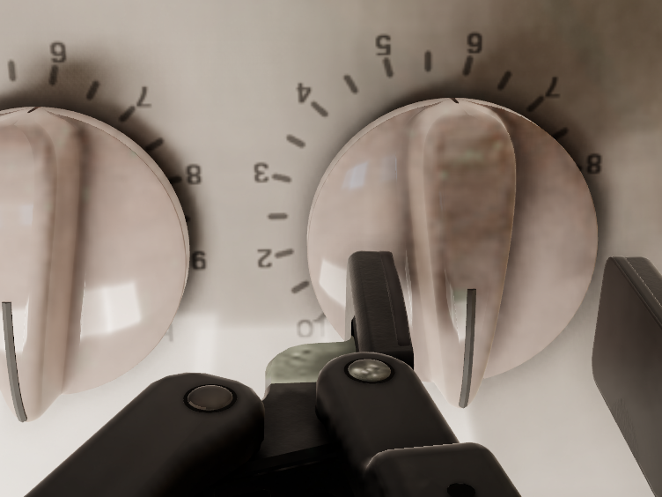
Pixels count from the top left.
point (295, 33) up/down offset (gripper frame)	4 cm up
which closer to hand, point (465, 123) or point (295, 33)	point (465, 123)
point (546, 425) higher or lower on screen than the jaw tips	lower
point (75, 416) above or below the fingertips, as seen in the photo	below
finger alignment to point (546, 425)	2 cm to the right, then 4 cm down
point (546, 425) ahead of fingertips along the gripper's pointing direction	2 cm
